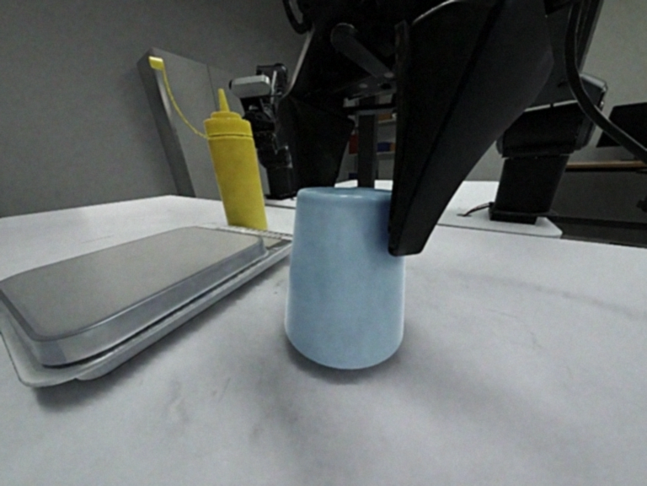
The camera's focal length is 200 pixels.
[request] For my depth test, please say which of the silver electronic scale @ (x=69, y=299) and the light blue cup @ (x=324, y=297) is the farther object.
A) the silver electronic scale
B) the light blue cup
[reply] A
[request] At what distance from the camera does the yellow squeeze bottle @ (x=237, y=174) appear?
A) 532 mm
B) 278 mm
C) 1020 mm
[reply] B
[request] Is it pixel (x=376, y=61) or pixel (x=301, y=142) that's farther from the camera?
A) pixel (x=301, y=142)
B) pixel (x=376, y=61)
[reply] A
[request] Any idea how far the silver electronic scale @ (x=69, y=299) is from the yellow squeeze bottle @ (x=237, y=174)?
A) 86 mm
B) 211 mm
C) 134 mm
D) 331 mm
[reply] B
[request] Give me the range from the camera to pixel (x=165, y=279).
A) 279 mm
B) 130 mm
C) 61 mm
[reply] B
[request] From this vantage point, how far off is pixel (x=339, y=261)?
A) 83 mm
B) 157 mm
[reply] A
